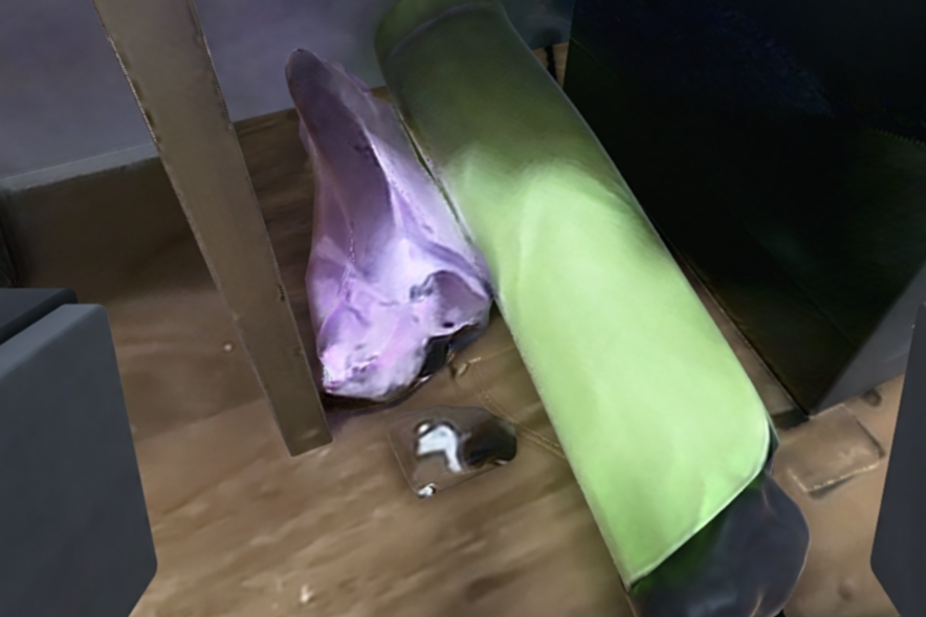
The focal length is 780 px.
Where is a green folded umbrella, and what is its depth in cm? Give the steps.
Pixel: (526, 180)
Edge pixels: (542, 402), (701, 301)
Size in the image = √((701 − 542)² + (402 − 301)²) = 188 px
Physical size ≈ 5.8 cm
Depth = focal length × physical size / size in the image = 780 × 5.8 / 188 = 24.1 cm
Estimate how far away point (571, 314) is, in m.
0.24
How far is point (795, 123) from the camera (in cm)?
22.4
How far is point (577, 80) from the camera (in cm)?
33.3
